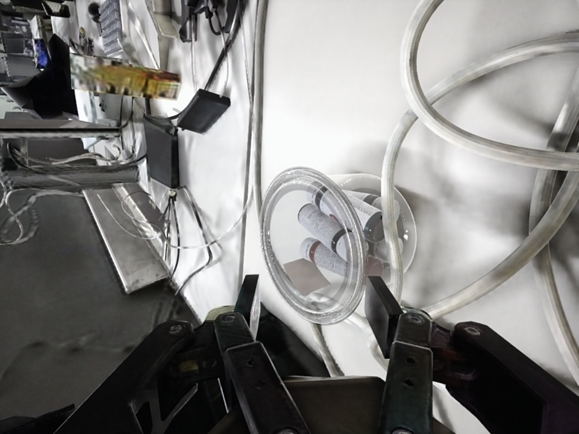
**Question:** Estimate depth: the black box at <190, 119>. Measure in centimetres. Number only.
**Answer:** 49.6

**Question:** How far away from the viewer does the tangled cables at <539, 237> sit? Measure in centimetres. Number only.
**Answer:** 16.5

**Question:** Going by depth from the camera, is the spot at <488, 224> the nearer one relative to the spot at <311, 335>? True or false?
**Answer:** true

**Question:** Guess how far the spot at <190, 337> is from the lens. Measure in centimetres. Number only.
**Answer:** 11.5

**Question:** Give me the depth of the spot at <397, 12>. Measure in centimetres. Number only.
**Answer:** 24.1

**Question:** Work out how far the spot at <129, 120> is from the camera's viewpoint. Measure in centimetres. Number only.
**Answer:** 93.1

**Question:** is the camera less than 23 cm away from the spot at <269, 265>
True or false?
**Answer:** false

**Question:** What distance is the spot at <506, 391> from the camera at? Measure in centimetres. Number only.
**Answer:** 9.7

